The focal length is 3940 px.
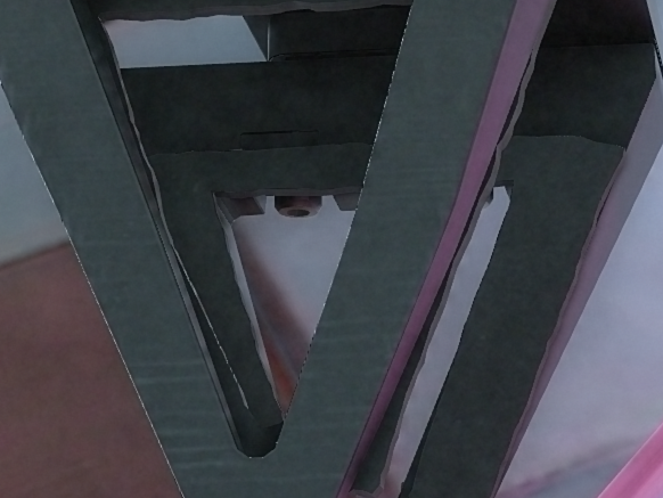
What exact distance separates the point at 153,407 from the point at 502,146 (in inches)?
1.73

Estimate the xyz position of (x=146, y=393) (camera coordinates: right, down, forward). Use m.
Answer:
(-0.018, 0.014, 0.387)

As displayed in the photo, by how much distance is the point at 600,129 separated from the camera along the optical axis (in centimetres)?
45.8

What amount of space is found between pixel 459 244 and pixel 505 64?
0.75 inches

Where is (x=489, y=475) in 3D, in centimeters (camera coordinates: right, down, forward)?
(1.8, 2.6, 44.3)

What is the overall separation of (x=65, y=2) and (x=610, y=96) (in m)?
0.093

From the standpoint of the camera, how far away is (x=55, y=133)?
0.389 m

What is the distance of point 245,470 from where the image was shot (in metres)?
0.384

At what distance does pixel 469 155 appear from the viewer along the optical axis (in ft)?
1.259

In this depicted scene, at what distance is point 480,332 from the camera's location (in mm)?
449

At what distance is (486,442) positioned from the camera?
445 millimetres

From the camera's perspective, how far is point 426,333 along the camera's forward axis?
0.389 m

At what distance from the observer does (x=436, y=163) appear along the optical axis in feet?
1.259

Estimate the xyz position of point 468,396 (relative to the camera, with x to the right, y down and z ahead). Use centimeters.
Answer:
(1.6, 1.7, 44.7)

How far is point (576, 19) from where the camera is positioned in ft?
1.497
